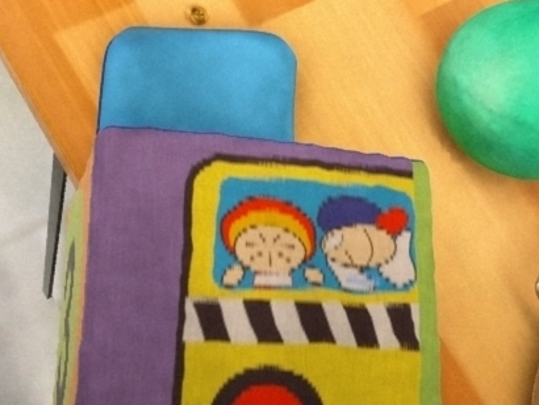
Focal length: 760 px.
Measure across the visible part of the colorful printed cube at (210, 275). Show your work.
Real size ≈ 8.4 cm
Edge pixels: (63, 282), (435, 266)
Size in pixels = √((435 − 63)² + (282 − 266)²) = 372 px
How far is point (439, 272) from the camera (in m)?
0.258
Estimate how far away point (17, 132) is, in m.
0.802
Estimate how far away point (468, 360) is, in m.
0.252
